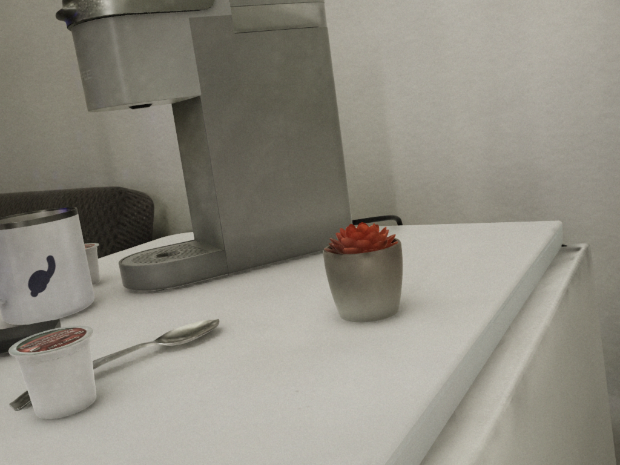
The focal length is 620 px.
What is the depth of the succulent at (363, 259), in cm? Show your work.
Real size: about 7.4 cm
Opposite edges: (359, 223), (371, 321)
Apparent size = sqrt((371 - 359)^2 + (321 - 223)^2) = 99 px
Depth = focal length * real size / apparent size = 620 * 7.4 / 99 = 46.3 cm
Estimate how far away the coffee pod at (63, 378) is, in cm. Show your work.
Real size: about 5.7 cm
Opposite edges: (47, 330), (75, 412)
Apparent size = sqrt((75 - 47)^2 + (412 - 330)^2) = 87 px
Depth = focal length * real size / apparent size = 620 * 5.7 / 87 = 40.6 cm
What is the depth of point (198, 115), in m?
0.660
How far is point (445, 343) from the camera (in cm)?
41.1
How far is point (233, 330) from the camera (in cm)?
49.8
